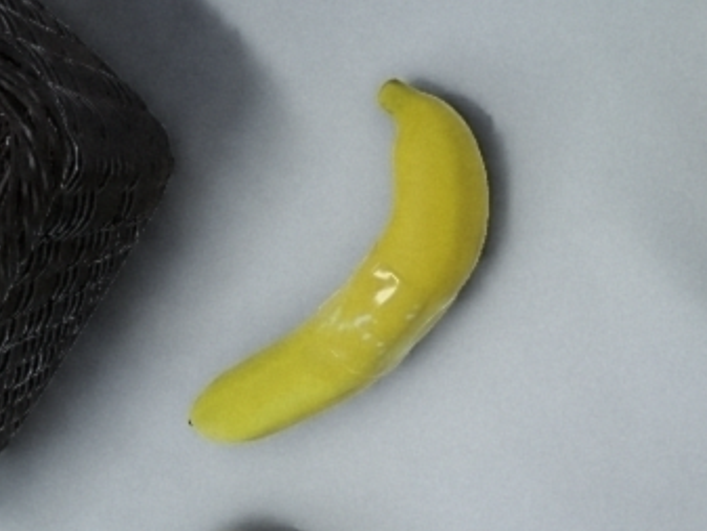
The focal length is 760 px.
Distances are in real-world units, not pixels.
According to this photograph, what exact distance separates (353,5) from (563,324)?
0.486 ft

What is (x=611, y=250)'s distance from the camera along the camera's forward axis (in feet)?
0.887

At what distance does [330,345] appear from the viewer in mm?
289

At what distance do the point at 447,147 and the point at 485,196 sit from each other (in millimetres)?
26

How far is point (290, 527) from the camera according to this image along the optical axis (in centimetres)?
35.6

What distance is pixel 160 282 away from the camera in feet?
1.199

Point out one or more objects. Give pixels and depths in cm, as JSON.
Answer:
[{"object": "yellow banana", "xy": [265, 389], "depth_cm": 30.7}]

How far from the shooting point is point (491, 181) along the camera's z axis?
0.940 feet

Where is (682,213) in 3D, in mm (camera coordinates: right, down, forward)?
(117, -19, 257)

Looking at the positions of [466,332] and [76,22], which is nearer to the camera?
[466,332]

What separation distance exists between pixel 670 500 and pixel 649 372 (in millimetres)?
50

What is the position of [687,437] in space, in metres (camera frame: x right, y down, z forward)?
(0.123, 0.063, 0.269)

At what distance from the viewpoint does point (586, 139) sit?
0.268 m

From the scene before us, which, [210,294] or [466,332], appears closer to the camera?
[466,332]

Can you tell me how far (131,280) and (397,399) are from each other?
14.1 centimetres

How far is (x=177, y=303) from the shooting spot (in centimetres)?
36.3

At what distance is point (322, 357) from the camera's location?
0.960ft
